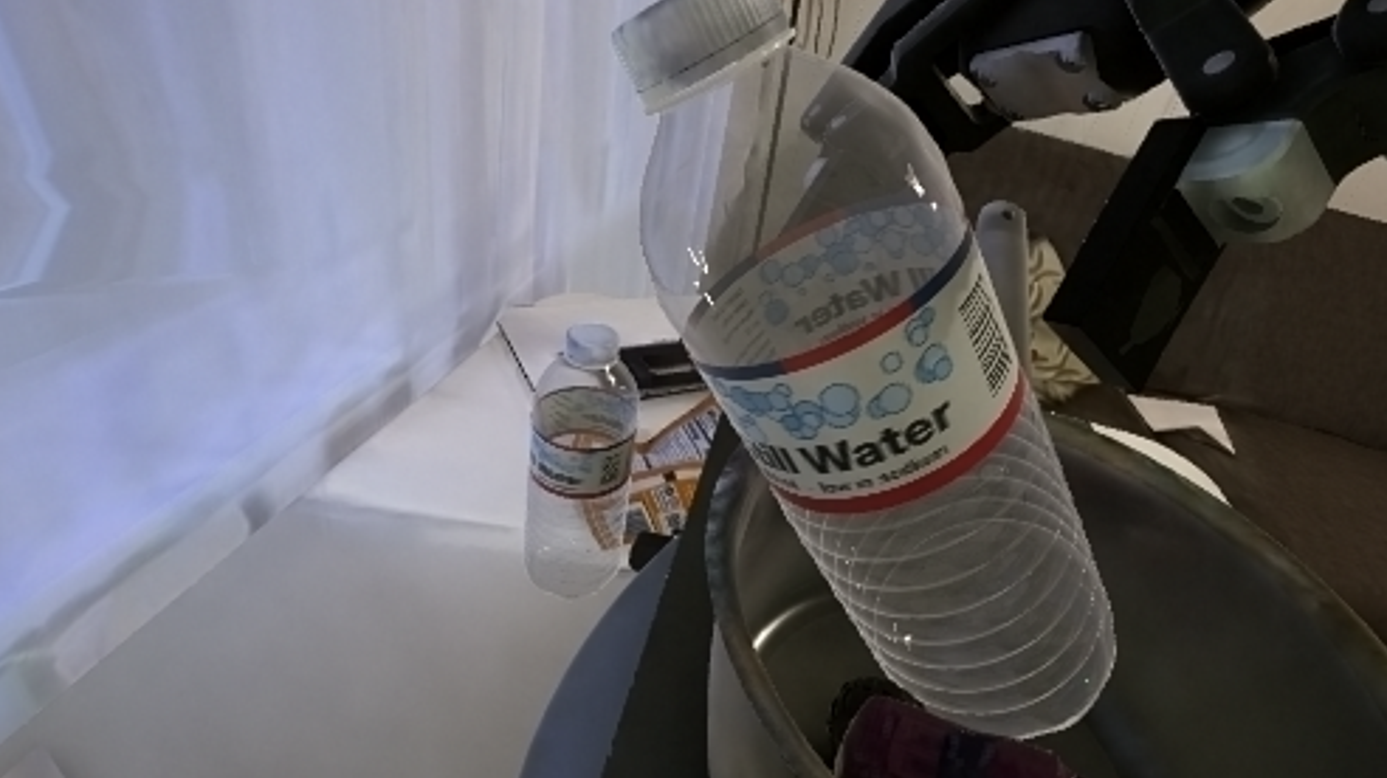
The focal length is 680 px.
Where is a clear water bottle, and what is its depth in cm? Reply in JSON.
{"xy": [742, 198], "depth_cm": 10.9}
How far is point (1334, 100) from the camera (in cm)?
9.3
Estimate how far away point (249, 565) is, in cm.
43.6
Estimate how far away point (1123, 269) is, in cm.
10.1
